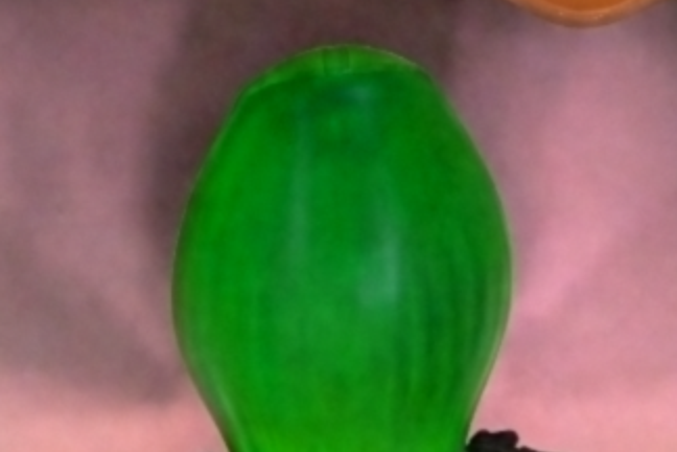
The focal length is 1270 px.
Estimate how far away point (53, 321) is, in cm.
14.3
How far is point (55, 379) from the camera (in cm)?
15.0
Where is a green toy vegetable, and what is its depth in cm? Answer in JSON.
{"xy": [331, 319], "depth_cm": 11.7}
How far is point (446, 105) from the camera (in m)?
0.113
